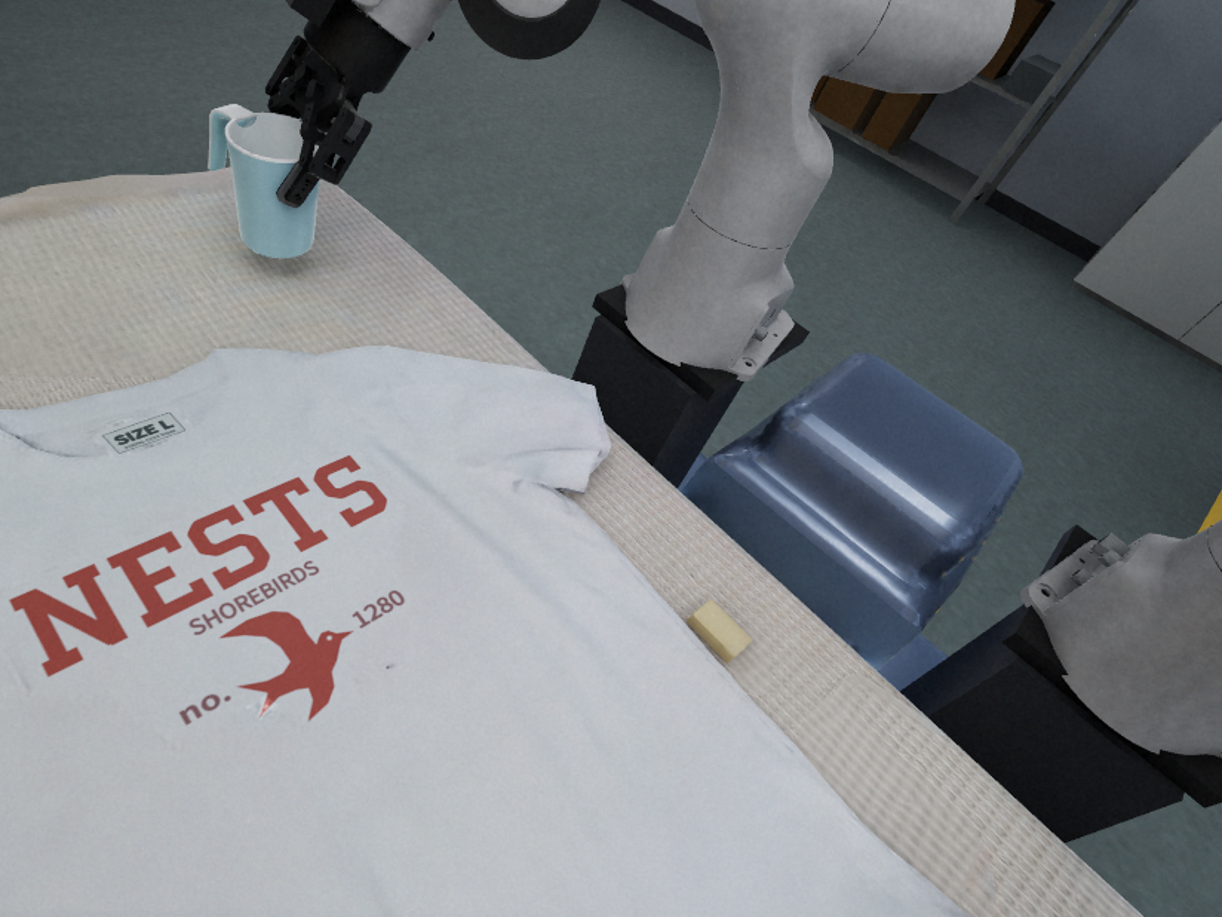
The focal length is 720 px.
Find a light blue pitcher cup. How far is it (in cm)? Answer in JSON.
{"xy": [263, 220], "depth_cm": 64.4}
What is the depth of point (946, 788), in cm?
50.6
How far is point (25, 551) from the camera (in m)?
0.458
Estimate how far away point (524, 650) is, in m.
0.497
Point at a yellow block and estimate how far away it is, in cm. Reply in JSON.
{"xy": [730, 634], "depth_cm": 53.5}
